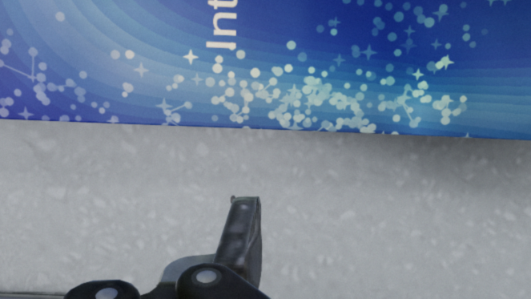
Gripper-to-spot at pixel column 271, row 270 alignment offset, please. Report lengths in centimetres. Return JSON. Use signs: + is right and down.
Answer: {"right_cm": -4.3, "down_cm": 6.1}
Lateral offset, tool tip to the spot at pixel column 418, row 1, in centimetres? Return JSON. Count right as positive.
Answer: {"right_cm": 0.8}
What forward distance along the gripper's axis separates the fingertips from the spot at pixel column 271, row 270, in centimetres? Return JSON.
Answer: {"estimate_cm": 6.6}
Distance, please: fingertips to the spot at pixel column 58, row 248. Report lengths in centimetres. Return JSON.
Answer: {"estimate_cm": 15.8}
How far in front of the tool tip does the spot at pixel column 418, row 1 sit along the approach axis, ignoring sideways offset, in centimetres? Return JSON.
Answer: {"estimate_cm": 3.0}
